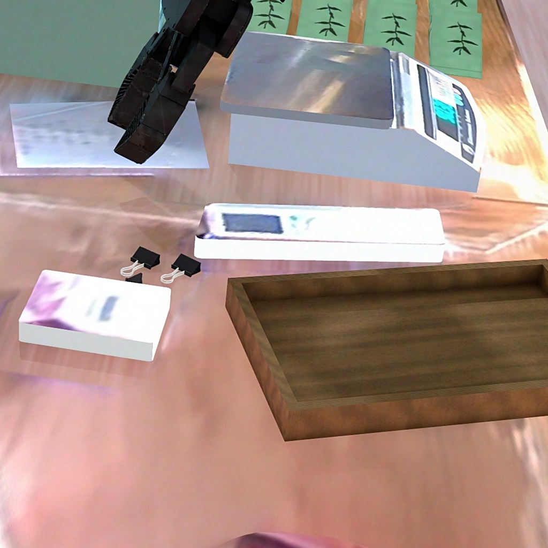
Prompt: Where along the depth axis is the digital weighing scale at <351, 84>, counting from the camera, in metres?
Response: about 1.199 metres

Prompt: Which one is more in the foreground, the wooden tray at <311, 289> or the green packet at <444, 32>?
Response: the wooden tray

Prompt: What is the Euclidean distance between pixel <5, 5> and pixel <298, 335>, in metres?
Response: about 0.518 metres

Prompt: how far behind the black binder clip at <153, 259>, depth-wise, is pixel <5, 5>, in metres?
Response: about 0.248 metres

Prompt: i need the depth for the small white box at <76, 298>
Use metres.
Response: about 0.930 metres

